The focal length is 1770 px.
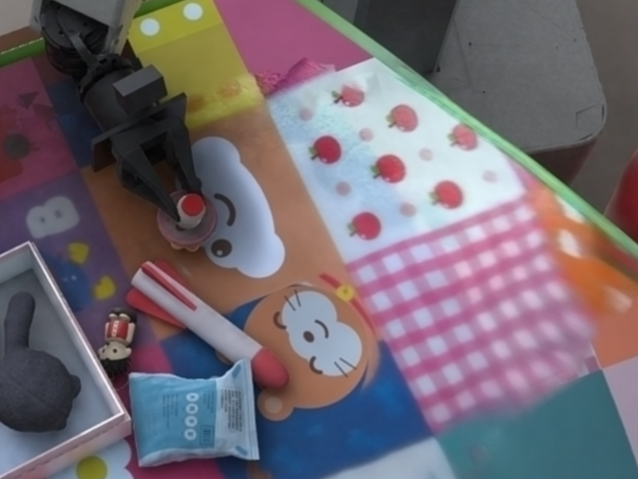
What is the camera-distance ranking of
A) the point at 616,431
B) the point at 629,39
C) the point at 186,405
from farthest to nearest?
the point at 629,39 → the point at 616,431 → the point at 186,405

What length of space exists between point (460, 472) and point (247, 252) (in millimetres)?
295

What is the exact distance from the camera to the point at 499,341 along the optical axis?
1.72m

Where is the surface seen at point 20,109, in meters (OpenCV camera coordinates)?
(-0.300, -0.131, 1.770)

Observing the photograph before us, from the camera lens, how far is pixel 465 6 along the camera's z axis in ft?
7.15

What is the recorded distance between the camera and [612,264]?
5.869 feet

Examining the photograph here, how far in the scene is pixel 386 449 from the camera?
167.0 cm

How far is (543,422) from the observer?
1.71m

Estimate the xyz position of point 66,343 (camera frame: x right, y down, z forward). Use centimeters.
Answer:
(-24.1, 9.9, 168.1)

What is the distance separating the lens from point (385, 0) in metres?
1.94

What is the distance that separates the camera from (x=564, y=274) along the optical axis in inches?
69.56

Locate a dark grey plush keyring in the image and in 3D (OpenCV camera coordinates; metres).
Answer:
[46, 401], at (-0.245, 0.146, 1.590)

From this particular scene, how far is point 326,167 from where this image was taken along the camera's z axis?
1781 mm

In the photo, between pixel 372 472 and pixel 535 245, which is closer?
pixel 372 472

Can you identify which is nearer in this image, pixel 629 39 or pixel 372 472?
pixel 372 472

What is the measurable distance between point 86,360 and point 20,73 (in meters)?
0.32

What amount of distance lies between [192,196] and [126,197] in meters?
0.12

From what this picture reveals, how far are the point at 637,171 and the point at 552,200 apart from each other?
0.20 meters
